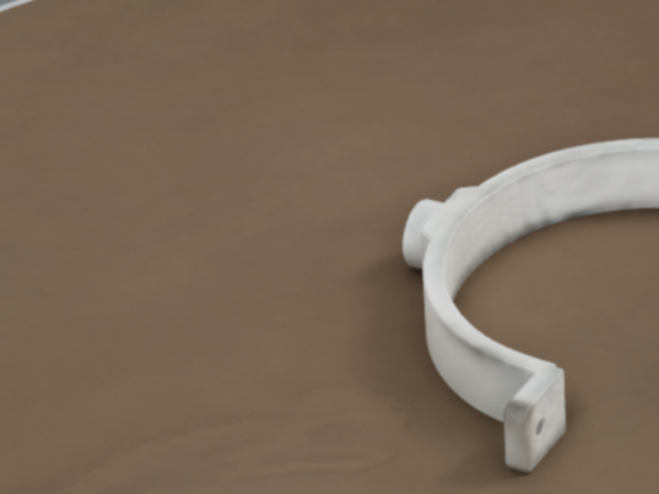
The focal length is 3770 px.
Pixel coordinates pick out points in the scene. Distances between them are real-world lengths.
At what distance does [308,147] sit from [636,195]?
10.4cm

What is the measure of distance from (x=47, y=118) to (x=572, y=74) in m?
0.161

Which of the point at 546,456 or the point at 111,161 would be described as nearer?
the point at 546,456

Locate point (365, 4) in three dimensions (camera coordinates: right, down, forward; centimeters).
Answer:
(1.1, -7.7, 119.6)

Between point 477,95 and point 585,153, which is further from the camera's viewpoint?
point 477,95

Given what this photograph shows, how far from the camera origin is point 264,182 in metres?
1.110

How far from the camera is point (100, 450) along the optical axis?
100.1cm

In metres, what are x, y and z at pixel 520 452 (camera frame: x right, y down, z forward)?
(0.050, 0.053, 0.975)

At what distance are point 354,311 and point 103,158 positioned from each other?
116 mm

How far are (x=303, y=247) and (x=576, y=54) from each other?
0.132 meters

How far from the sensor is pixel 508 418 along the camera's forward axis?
972 mm

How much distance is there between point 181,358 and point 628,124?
0.565ft

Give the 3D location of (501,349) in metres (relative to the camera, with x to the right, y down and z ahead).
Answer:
(0.045, 0.027, 0.993)

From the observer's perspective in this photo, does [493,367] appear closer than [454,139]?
Yes

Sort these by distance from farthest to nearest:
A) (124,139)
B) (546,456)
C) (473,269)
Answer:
(124,139) > (473,269) > (546,456)

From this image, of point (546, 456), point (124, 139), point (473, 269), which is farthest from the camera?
point (124, 139)

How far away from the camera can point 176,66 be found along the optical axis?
3.838 ft

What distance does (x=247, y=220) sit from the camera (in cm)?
109.3

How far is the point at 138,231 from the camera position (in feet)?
3.579

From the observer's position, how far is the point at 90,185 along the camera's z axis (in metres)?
1.114

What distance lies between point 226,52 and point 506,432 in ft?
0.793

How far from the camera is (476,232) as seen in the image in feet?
3.470

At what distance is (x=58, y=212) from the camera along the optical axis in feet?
3.615
